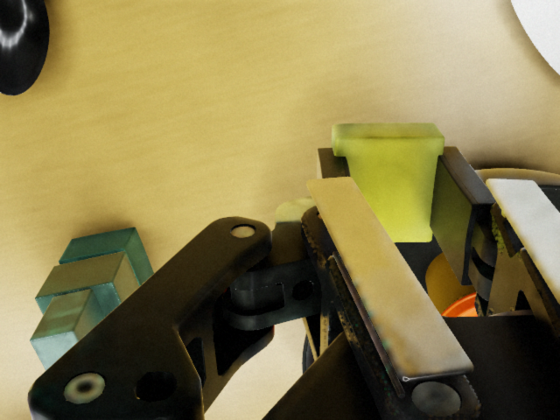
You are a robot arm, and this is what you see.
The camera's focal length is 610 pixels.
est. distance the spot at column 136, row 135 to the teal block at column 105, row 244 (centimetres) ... 6
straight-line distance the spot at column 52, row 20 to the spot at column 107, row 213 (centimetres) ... 10
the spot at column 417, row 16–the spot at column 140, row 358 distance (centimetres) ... 22
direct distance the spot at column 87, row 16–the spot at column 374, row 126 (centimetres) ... 16
